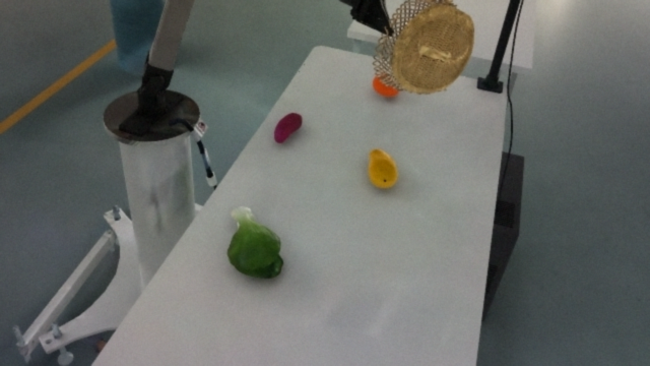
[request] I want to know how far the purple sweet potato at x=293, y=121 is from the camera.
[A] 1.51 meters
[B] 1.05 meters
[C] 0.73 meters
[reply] A
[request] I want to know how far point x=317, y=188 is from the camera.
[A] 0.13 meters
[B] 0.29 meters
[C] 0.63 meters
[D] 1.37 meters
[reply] D
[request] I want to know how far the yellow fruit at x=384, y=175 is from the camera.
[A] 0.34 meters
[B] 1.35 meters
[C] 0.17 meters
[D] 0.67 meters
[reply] B
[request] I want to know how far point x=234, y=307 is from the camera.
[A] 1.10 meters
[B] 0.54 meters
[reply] A
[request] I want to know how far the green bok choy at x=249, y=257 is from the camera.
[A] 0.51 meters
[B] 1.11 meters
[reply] B
